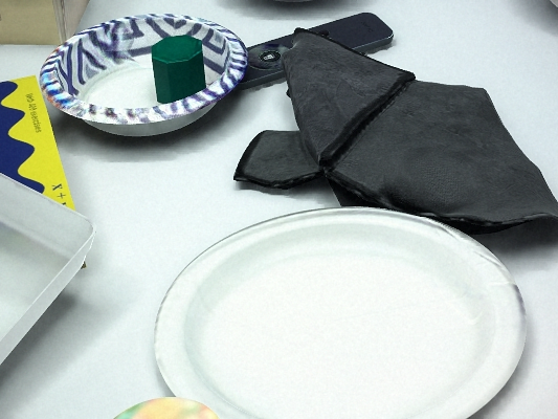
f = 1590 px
Along the camera's viewing axis, the patterned bowl at pixel (108, 68) is 1214 millimetres out.
From the viewpoint of this photo, pixel (315, 274) is 1006 millimetres away.
Relative to the camera, the dark gray cloth at pixel (359, 111) sits at a depth of 1083 millimetres.
The distance from the camera to pixel (67, 22) is 1249 millimetres.
The picture puts pixel (222, 226) at a depth of 1056 millimetres.
